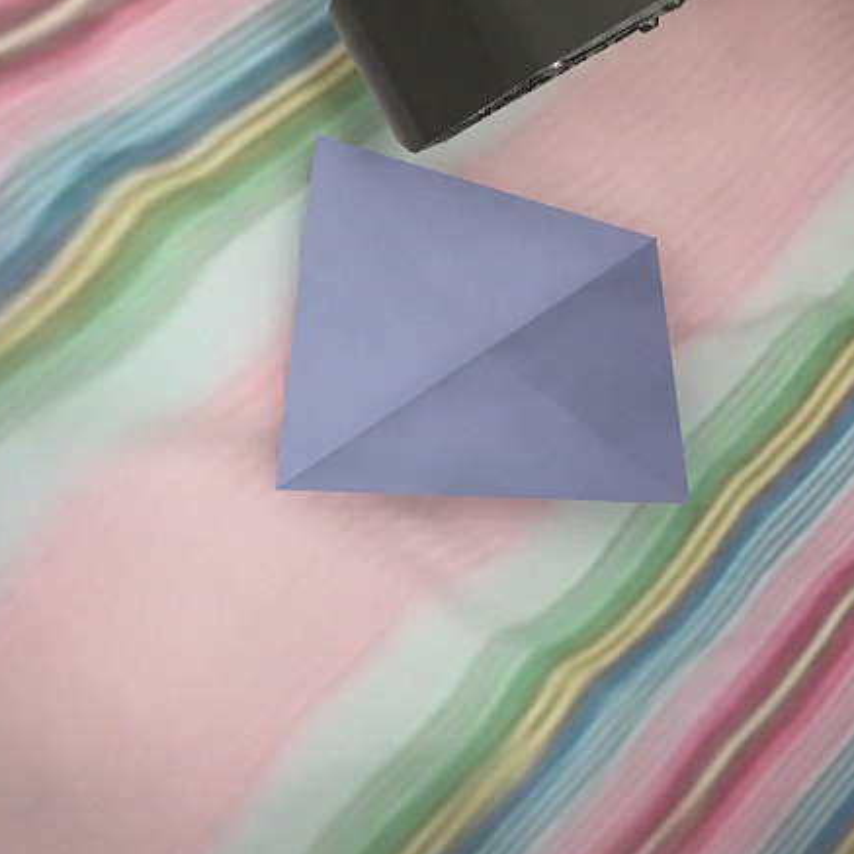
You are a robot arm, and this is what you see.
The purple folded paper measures 70 millimetres across.
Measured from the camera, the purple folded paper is 291 millimetres away.
